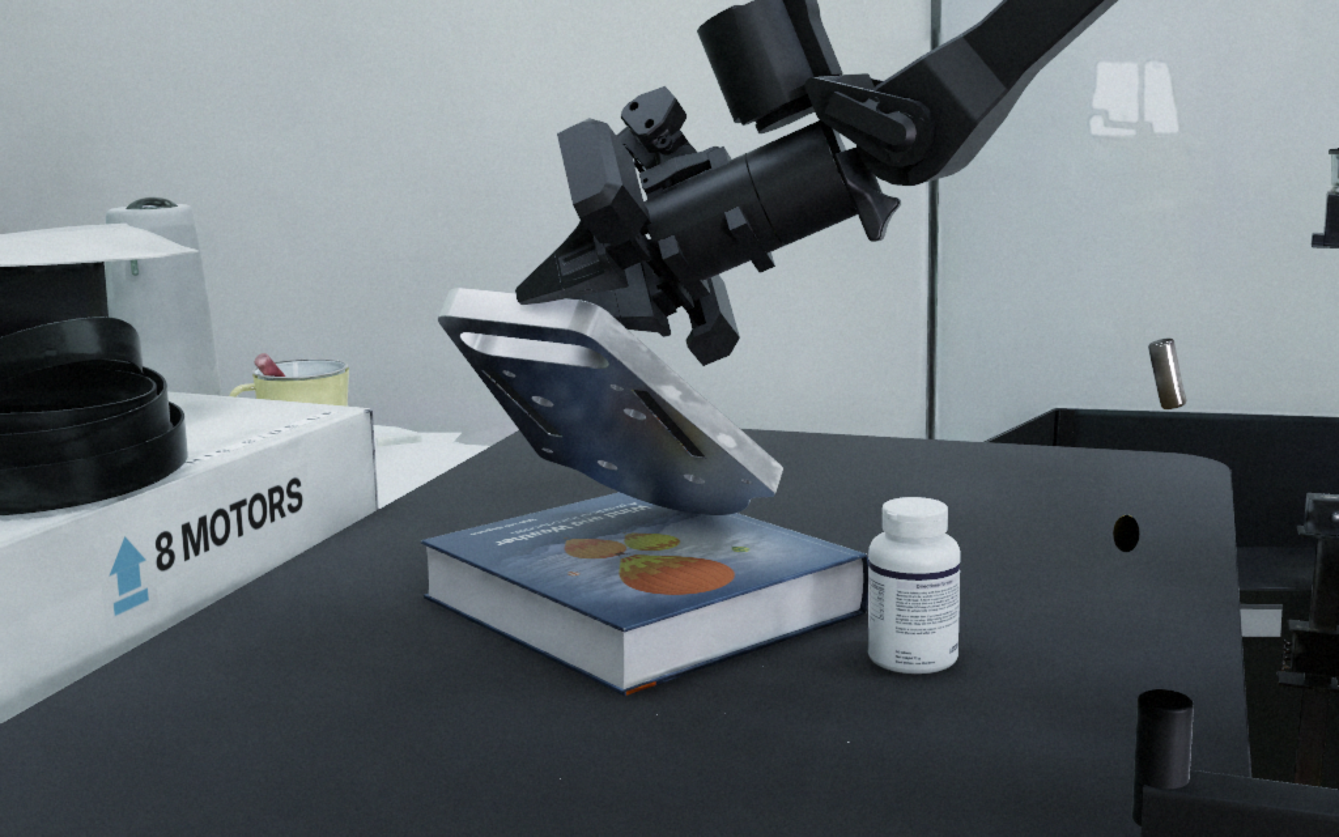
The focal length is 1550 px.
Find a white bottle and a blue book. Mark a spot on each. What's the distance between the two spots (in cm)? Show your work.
White bottle: pixel (906, 633), depth: about 94.2 cm
Blue book: pixel (636, 586), depth: about 98.5 cm
Difference in the image plane: about 16.7 cm
Depth difference = 98.5 - 94.2 = 4.3 cm
Straight-line distance = sqrt(difference in the image plane^2 + depth difference^2) = sqrt(16.7^2 + 4.3^2) = 17.2 cm
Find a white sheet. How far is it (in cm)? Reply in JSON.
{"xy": [122, 242], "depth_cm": 129.9}
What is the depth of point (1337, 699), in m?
2.006
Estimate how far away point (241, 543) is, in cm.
117.1
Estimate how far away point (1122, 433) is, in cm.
217.3
